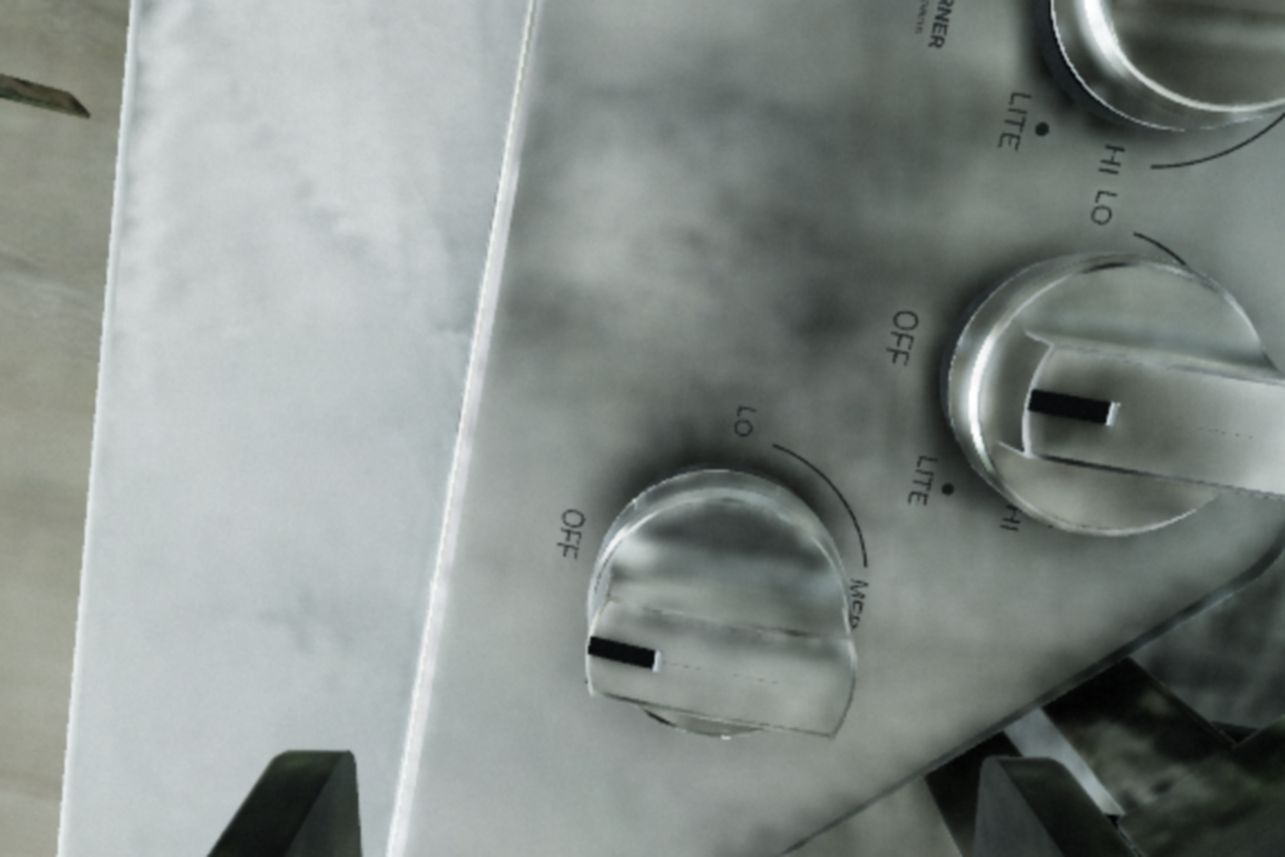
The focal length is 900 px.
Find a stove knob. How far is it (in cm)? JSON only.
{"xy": [764, 646], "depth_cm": 12.4}
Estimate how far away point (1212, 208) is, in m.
0.146
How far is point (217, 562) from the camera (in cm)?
17.6
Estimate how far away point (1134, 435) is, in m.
0.115
